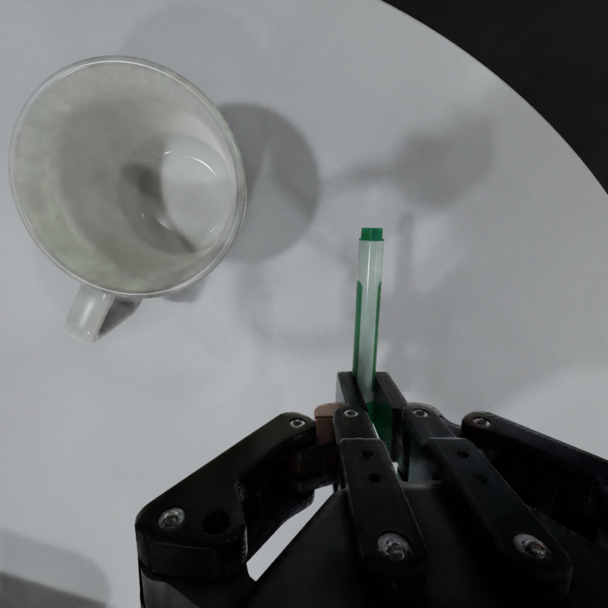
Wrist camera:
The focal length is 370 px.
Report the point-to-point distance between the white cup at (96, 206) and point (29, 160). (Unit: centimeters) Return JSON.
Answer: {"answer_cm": 4.3}
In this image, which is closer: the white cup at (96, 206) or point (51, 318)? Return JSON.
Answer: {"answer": "white cup at (96, 206)"}
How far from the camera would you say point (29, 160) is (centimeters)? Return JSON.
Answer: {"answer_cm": 15.0}
